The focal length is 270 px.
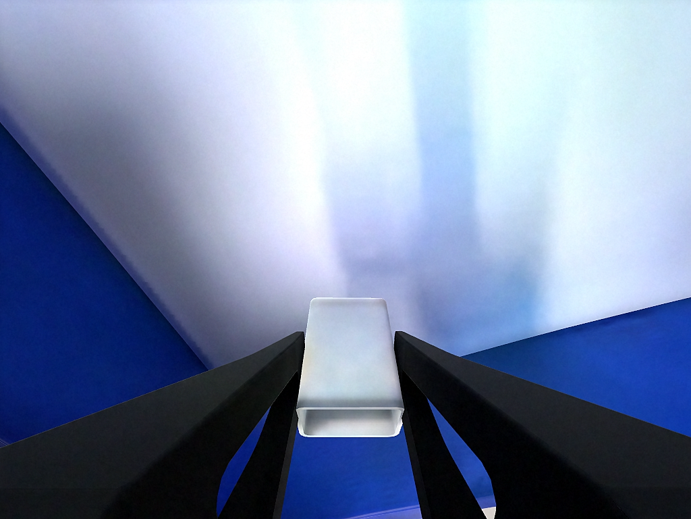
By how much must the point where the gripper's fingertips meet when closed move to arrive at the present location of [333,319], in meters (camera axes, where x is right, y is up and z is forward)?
(-0.006, 0.008, 0.008)

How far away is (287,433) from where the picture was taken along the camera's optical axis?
7.3 centimetres

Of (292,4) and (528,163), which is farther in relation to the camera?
(528,163)

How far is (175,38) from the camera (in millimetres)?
117

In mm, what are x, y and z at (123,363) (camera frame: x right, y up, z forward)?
(-127, -59, 153)

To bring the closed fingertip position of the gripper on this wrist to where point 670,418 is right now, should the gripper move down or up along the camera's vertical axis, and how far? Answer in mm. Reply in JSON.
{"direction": "down", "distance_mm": 50}

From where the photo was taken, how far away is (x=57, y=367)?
4.97 inches

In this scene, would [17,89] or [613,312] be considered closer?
[17,89]

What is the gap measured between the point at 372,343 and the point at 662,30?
0.609 feet

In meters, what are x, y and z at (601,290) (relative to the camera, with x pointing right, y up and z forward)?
(0.173, -0.021, 0.181)

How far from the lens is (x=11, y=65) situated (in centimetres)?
12.0

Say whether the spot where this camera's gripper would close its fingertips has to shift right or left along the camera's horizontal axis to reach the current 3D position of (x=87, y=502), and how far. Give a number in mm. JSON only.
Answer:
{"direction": "left", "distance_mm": 21}

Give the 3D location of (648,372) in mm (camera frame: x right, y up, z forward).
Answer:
(178, -66, 158)

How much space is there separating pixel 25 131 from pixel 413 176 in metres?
0.196

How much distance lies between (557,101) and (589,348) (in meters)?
0.157

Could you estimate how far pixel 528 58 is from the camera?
0.400ft

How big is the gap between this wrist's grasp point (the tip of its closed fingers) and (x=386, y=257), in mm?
81

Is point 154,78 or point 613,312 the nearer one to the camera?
point 154,78

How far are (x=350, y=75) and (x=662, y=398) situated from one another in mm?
235

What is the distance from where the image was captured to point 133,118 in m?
0.131

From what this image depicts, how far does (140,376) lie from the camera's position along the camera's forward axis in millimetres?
160

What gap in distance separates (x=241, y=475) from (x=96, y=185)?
0.537 feet

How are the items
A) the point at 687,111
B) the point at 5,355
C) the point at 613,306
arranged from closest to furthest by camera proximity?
the point at 5,355
the point at 687,111
the point at 613,306

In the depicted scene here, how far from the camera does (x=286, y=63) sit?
0.399 ft

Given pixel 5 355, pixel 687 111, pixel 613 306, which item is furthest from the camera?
pixel 613 306

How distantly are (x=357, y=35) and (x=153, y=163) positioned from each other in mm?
118

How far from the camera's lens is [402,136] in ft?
0.447
